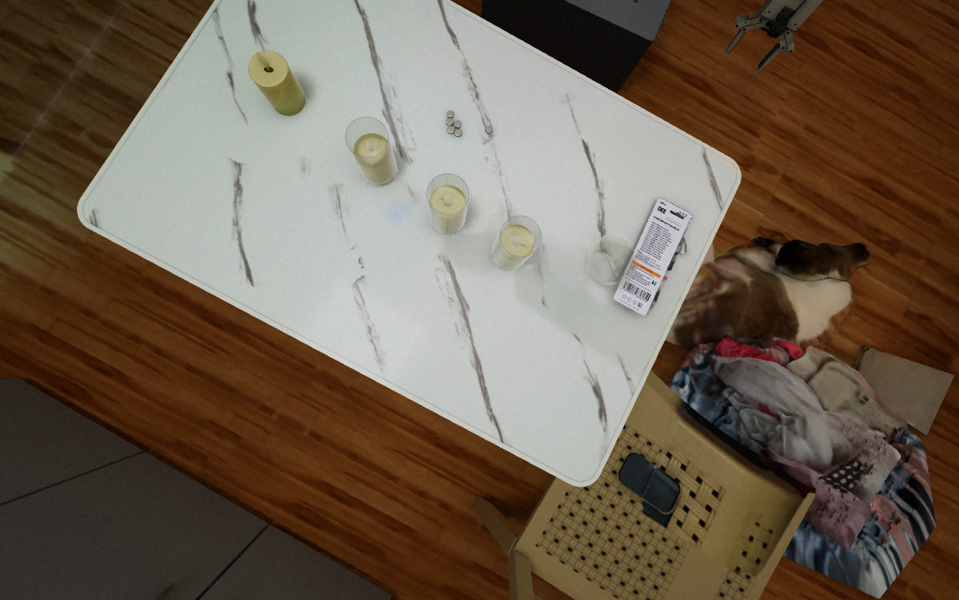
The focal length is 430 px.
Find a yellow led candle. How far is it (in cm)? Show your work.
Position in the image: (281, 82)
Edge pixels: (256, 53), (300, 112)
Size in the image = √((300 − 256)² + (112 − 53)²) = 74 px
Actual size ≈ 9.7 cm
Depth = focal length × actual size ÷ size in the image = 430 × 9.7 ÷ 74 = 56.4 cm
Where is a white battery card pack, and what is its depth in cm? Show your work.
Position in the image: (641, 292)
Edge pixels: (628, 307), (675, 205)
Size in the image = √((675 − 628)² + (307 − 205)²) = 112 px
Actual size ≈ 17.1 cm
Depth = focal length × actual size ÷ size in the image = 430 × 17.1 ÷ 112 = 65.7 cm
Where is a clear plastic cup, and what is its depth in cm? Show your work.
Position in the image: (613, 265)
Edge pixels: (611, 235), (611, 287)
Size in the image = 287 − 235 = 52 px
Actual size ≈ 7.2 cm
Depth = focal length × actual size ÷ size in the image = 430 × 7.2 ÷ 52 = 59.5 cm
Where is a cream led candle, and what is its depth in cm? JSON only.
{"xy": [522, 235], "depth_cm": 55.5}
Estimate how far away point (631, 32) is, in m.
1.145
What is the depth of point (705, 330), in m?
1.241
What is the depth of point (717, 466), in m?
0.945
